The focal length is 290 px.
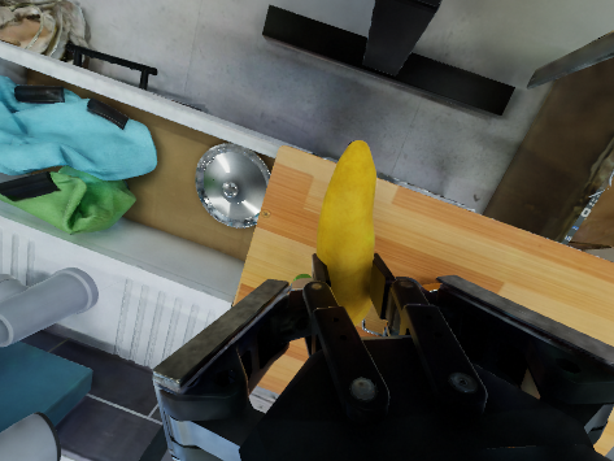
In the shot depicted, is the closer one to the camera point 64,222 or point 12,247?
point 64,222

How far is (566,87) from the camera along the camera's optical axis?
620mm

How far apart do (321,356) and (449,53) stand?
0.840 m

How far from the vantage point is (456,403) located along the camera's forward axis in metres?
0.068

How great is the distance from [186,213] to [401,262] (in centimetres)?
27.0

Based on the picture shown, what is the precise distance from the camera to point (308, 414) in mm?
70

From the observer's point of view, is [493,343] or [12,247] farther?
[12,247]

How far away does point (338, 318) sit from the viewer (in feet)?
0.315

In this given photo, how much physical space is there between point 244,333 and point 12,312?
263 millimetres

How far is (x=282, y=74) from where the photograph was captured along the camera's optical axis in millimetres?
757

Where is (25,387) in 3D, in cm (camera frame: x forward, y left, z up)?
(23.1, 22.6, -12.6)

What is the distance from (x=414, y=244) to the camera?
0.819ft

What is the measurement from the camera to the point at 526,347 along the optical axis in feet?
0.311

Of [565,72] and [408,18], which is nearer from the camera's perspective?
[565,72]

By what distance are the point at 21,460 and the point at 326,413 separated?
21.1 centimetres

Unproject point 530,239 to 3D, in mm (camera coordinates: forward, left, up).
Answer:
(236, -185, -8)

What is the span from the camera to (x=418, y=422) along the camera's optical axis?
0.068 m
